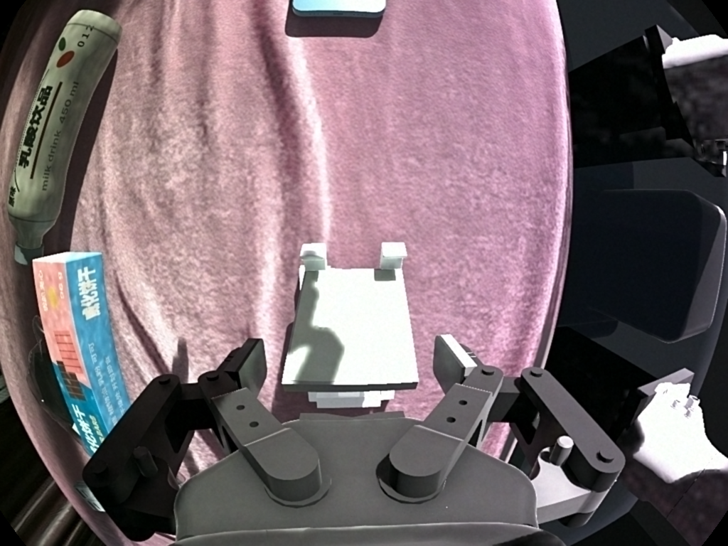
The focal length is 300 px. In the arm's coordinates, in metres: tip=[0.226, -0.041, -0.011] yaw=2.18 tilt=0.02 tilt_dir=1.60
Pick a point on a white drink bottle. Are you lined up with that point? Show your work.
White drink bottle: at (41, 181)
Where the gripper would land: (348, 338)
Gap right in the picture ≈ -0.252 m
Gap up in the picture ≈ 0.115 m
Picture right, in the arm's axes = (cos(yaw), sin(yaw)) = (cos(2.18), sin(2.18)) = (-0.572, 0.820)
Picture up, in the arm's axes = (-sin(yaw), cos(yaw)) = (-0.820, -0.572)
Move = gap right × picture right + gap up × picture up = -0.252 × (-0.572, 0.820) + 0.115 × (-0.820, -0.572) = (0.050, -0.272) m
Target = tip + move = (0.226, -0.041) + (0.050, -0.272) = (0.276, -0.313) m
Distance to move = √(0.050² + (-0.272)²) = 0.277 m
Lined up (within 0.02 m)? 0.277 ≥ 0.02, so no
